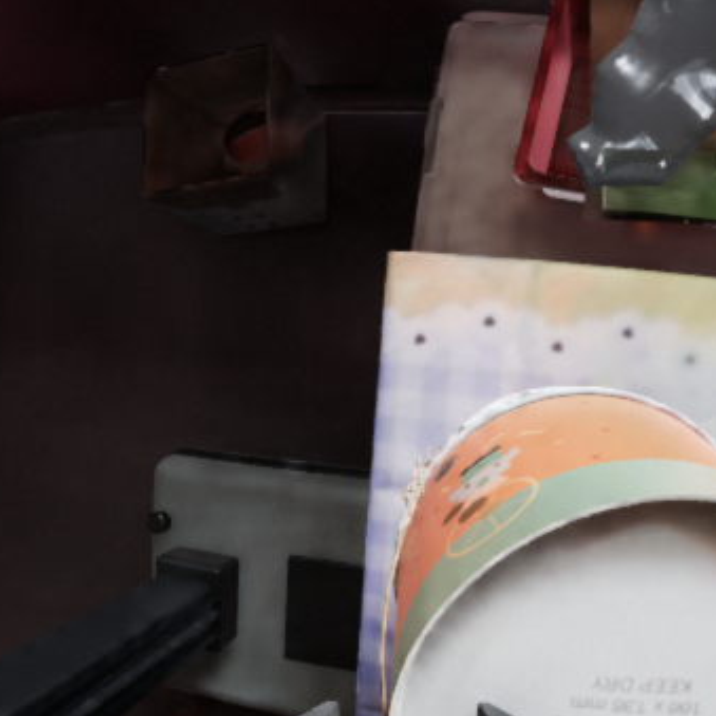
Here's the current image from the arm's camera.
nearest pick (the paper bucket seen at [653, 594], the surface at [81, 203])	the paper bucket seen at [653, 594]
the surface at [49, 389] distance from viewpoint	1438 mm
depth margin the surface at [626, 260] over the shiny grey plastic bag seen at [660, 110]	224 mm
closer to viewer the surface at [594, 355] vs the surface at [573, 108]	the surface at [594, 355]
distance from the shiny grey plastic bag seen at [660, 110] to the paper bucket seen at [653, 594]	611 mm
the surface at [77, 233] distance to camera	1439 mm
